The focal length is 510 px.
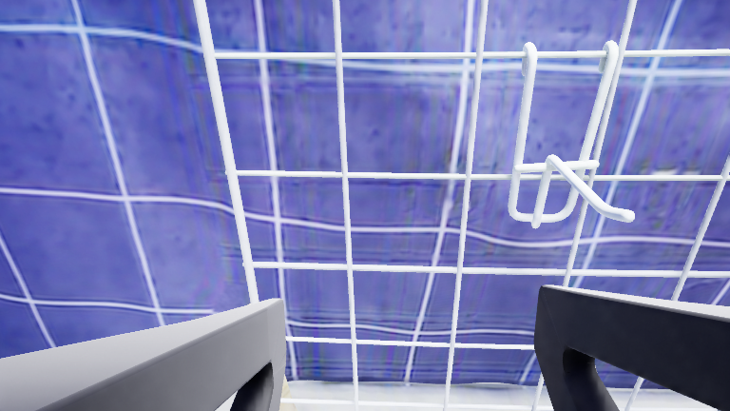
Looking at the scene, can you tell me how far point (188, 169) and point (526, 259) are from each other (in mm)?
230

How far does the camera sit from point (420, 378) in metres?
0.470

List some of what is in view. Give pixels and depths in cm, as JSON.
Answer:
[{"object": "white wire grid rack", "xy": [233, 179], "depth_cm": 21.5}, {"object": "white hook", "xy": [566, 171], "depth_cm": 17.9}]

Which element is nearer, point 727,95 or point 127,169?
point 727,95

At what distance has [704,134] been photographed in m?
0.283

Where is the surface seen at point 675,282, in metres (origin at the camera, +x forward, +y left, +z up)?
(0.356, -0.218, -0.054)

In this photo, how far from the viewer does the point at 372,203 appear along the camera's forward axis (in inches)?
12.20

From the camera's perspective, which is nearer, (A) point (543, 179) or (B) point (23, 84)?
(A) point (543, 179)

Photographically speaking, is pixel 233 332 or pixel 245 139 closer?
pixel 233 332

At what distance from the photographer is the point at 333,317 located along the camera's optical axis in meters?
0.405

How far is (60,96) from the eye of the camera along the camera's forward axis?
302 millimetres

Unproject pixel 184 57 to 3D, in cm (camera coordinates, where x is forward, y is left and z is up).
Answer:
(26.5, 9.4, 7.7)

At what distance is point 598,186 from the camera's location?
0.311 meters

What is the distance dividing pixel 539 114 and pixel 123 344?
0.887ft

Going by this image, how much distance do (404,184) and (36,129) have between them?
23.6 centimetres

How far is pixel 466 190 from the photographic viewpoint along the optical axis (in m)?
0.211

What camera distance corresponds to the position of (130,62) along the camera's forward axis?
0.279 m

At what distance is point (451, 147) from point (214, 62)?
0.141 meters
